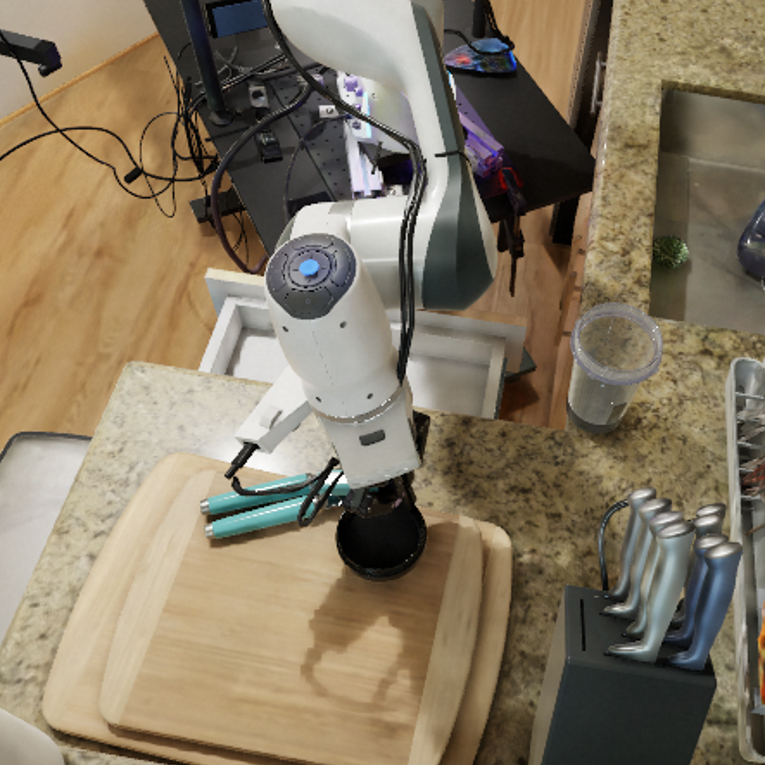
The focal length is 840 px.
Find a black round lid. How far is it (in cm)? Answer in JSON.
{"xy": [380, 548], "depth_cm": 89.7}
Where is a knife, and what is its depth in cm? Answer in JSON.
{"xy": [660, 596], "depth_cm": 66.6}
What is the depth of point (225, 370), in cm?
121.2
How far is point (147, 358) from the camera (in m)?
2.072
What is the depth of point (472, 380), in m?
1.236
